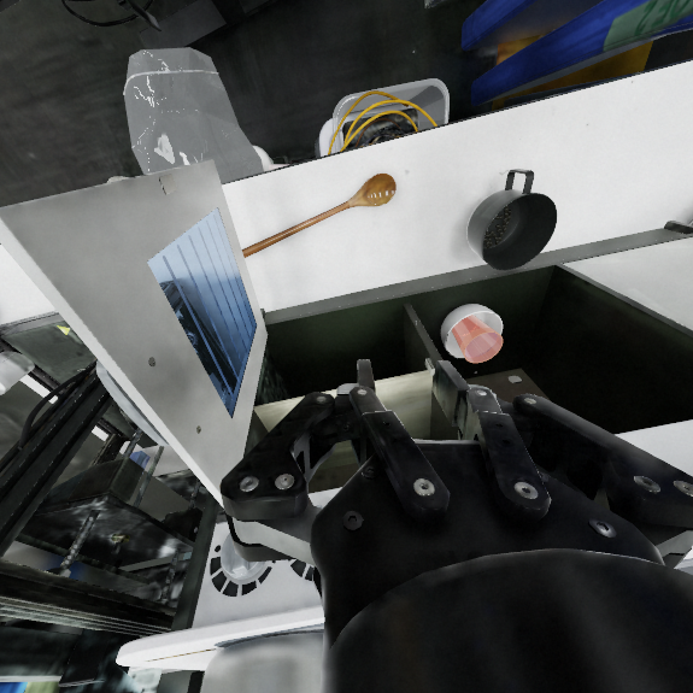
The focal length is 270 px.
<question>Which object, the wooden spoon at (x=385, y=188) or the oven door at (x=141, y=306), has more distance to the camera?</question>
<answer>The wooden spoon</answer>
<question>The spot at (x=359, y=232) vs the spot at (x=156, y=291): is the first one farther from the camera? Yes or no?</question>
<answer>Yes</answer>
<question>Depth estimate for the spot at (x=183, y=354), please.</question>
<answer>Approx. 23.6 cm</answer>
